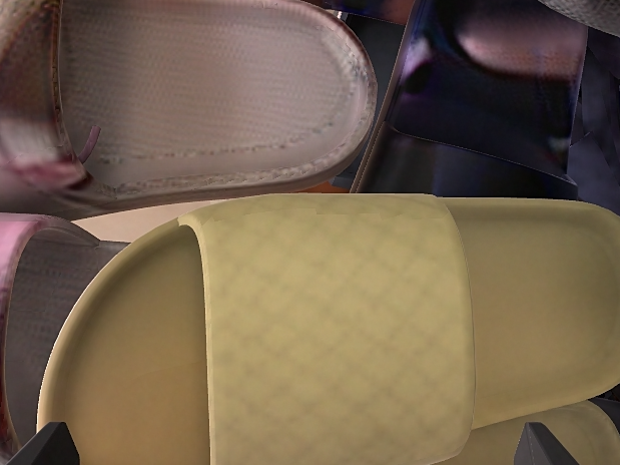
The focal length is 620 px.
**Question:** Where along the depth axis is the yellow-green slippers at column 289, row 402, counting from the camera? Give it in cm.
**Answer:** 17.8cm

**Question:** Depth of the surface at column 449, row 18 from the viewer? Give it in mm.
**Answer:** 306mm

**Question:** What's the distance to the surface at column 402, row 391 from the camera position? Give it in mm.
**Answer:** 180mm

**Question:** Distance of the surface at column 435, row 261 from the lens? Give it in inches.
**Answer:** 7.2in

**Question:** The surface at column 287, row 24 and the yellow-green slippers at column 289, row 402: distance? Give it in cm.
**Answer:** 18.0cm

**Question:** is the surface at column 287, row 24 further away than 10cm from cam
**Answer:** yes

